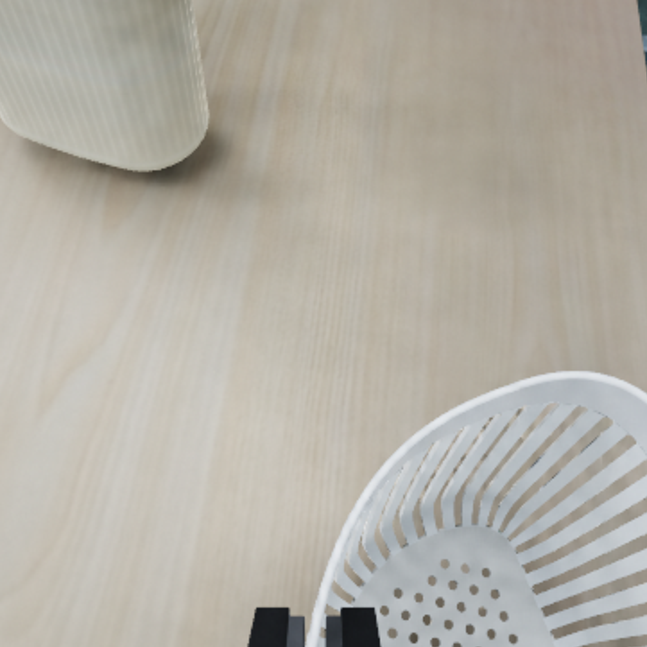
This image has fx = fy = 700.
Camera distance of the spot at (x=199, y=456)? -> 272 mm
camera to the spot at (x=122, y=405) distance pls -> 279 mm
The spot at (x=359, y=60) nearer to the lens than the spot at (x=314, y=534)? -> No
At what distance from the camera does the spot at (x=309, y=250) appear? -> 313 mm
